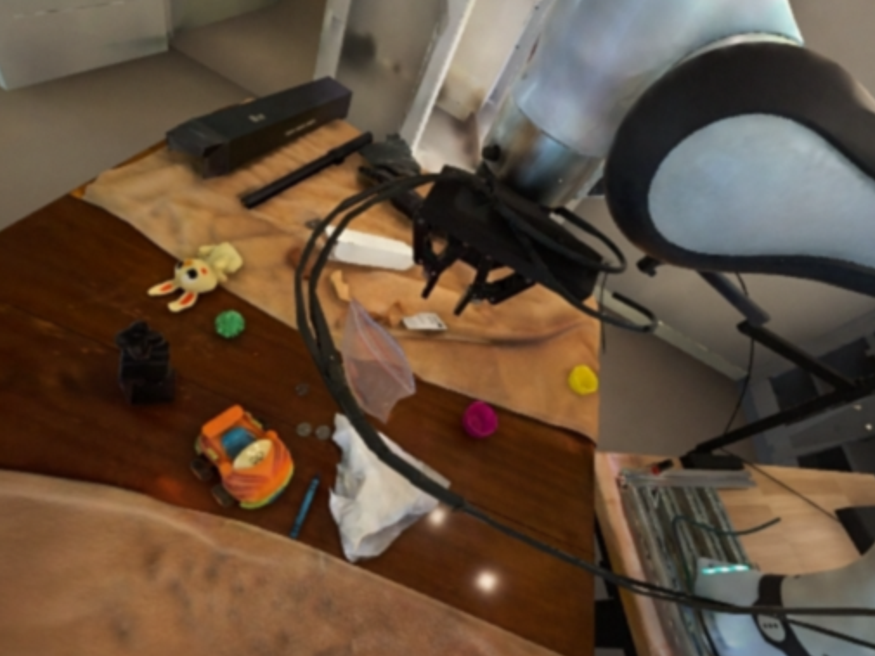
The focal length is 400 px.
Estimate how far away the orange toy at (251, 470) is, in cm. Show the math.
True size ≈ 12.2 cm
Opposite edges: (208, 423), (275, 496)
Size in the image = √((275 - 208)² + (496 - 423)²) = 99 px
Distance = focal length × true size / size in the image = 400 × 12.2 / 99 = 49.3 cm
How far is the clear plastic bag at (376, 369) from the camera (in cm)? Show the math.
True size ≈ 15.3 cm
Opposite edges: (348, 313), (394, 404)
Size in the image = √((394 - 348)² + (404 - 313)²) = 102 px
Distance = focal length × true size / size in the image = 400 × 15.3 / 102 = 60.0 cm
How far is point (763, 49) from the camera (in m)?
0.156
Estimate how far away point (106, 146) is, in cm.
161.3
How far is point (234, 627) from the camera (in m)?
0.431
